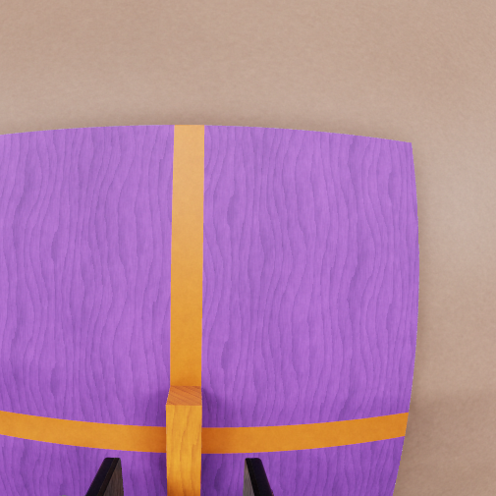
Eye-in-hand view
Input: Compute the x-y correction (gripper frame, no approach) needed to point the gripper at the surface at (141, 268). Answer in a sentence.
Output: The sideways and vertical offset from the gripper's axis to the surface at (141, 268) is 0.7 inches left and 3.3 inches up.
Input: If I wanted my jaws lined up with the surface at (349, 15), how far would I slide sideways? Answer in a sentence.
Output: I need to move sideways to line up with the surface at (349, 15), and the move is 4.0 inches right.
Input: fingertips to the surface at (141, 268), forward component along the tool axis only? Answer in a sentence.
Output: The surface at (141, 268) lies ahead of the gripper tips, along the gripper axis, by 1.2 inches.
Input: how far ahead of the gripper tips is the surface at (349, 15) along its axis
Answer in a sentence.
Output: Along the gripper's pointing direction, the surface at (349, 15) lies ahead of the fingertips by 2.0 inches.
